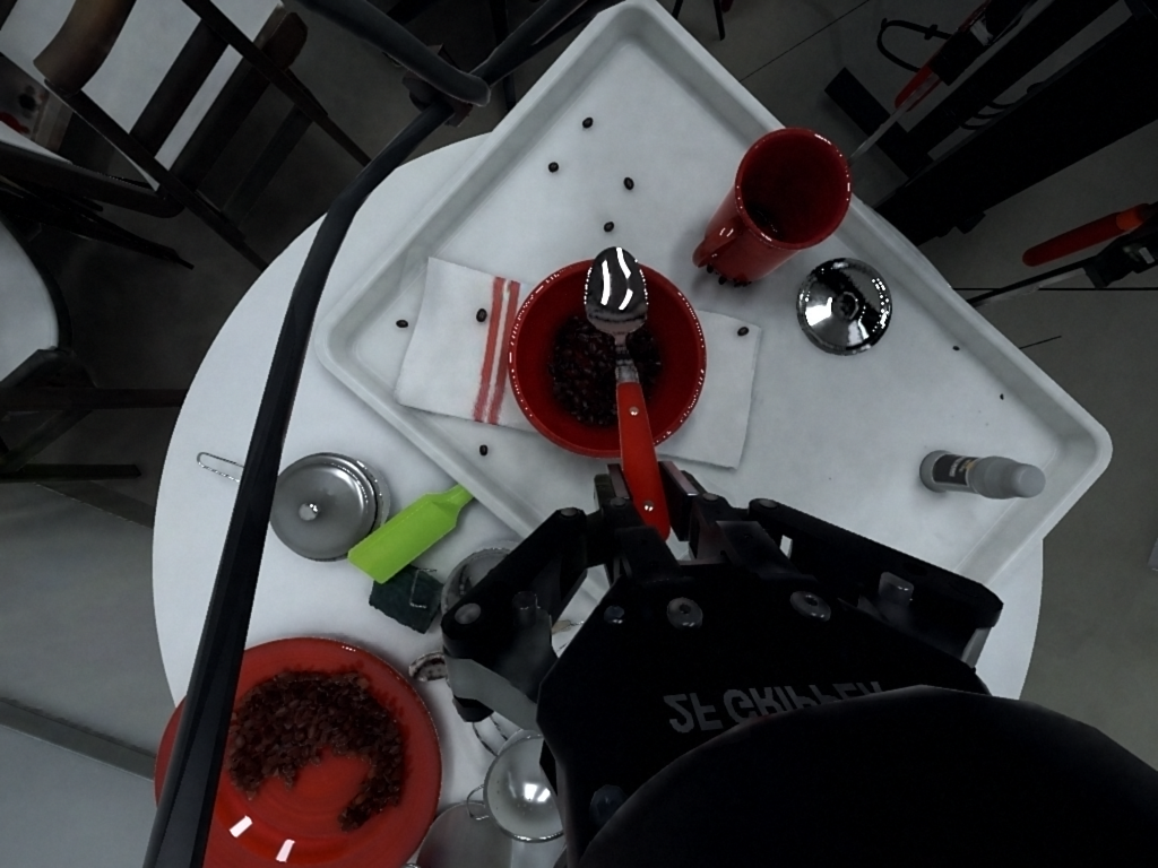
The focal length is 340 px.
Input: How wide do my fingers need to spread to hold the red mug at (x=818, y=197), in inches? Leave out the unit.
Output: 3.3
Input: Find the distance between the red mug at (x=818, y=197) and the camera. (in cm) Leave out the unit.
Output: 28.9
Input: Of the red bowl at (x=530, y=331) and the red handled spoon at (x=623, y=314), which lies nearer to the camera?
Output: red handled spoon
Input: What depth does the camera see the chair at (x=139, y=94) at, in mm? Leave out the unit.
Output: 682
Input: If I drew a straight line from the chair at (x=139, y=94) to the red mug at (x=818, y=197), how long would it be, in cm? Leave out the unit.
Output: 124.7
